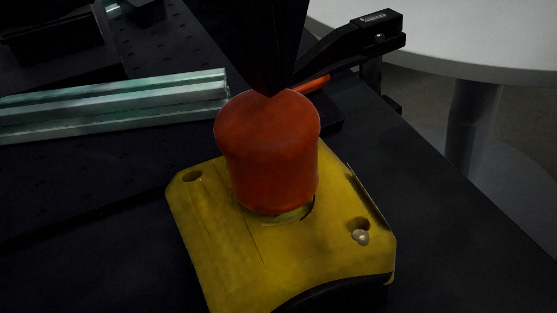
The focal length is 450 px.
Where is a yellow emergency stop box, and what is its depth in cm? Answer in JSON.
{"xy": [332, 255], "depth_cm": 16.6}
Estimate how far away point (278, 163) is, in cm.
14.6
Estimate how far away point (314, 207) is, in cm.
18.0
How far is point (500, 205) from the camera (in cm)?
123.0
